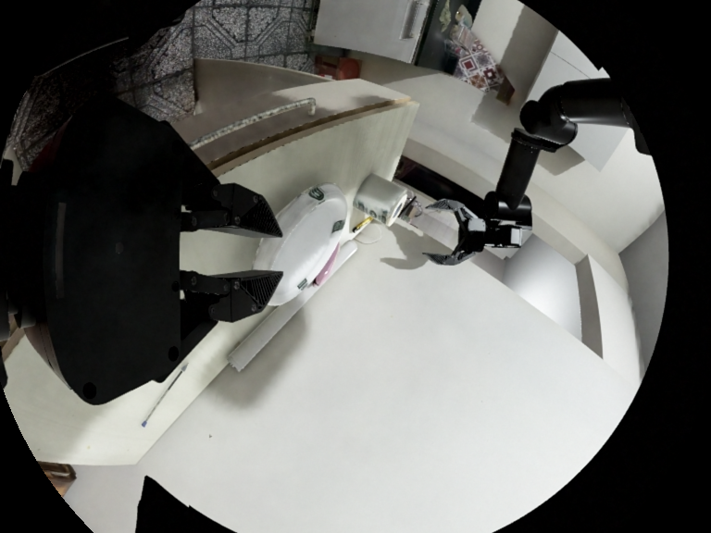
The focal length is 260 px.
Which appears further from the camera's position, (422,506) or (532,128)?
(532,128)

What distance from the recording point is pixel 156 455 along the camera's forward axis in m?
0.279

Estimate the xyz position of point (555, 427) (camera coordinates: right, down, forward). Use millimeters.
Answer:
(526, 426, 438)

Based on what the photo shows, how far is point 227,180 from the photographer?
0.215m

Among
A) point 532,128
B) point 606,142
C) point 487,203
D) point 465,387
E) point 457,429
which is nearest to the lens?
point 532,128

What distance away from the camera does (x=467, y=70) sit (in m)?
1.186

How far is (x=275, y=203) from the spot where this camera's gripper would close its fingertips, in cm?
13.4

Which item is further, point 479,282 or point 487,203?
point 479,282

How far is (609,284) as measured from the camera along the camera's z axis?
0.936m

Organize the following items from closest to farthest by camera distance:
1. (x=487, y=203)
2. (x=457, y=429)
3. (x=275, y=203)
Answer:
(x=275, y=203) < (x=457, y=429) < (x=487, y=203)

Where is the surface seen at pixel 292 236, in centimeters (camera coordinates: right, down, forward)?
(-8.0, -3.8, 31.7)

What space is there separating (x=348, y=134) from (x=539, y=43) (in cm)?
160.3

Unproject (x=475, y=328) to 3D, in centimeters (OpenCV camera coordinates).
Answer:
(30.6, 15.7, 59.6)

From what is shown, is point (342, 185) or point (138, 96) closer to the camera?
point (342, 185)

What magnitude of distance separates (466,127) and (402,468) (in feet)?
6.112

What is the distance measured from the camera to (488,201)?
0.595 m

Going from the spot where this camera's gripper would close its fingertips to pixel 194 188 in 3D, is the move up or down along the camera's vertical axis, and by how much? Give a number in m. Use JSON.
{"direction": "up", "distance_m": 0.026}

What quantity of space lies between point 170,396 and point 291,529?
1.001 ft

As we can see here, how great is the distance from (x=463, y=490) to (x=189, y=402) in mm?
558

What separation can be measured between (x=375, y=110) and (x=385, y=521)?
2.419ft

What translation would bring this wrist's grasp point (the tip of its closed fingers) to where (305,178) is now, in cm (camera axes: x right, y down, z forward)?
(0.2, -11.1, 13.7)

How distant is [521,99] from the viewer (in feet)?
3.648

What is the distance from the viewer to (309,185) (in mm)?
354

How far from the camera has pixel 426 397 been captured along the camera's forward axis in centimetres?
47.7

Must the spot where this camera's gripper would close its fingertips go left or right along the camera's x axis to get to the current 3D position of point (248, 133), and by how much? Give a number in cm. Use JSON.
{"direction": "left", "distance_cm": 5.3}

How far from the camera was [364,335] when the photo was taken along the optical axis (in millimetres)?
564

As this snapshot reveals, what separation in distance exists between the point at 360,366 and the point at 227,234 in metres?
0.388
